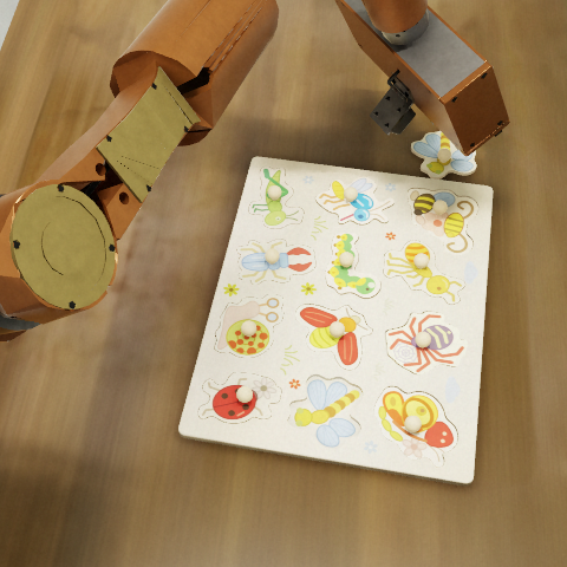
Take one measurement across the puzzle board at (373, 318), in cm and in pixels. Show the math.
Physical size ≈ 22.3 cm
Edge pixels: (215, 292), (482, 337)
Size in pixels = √((482 - 215)² + (337 - 292)²) = 271 px
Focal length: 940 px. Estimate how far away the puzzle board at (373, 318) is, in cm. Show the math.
Depth = focal length · physical size / size in pixels = 940 · 22.3 / 271 = 77.4 cm
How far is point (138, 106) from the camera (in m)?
0.451
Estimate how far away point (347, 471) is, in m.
0.699
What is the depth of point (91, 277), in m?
0.415
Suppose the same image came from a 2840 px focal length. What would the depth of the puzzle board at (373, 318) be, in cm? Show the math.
Depth = focal length · physical size / size in pixels = 2840 · 22.3 / 271 = 233.7 cm
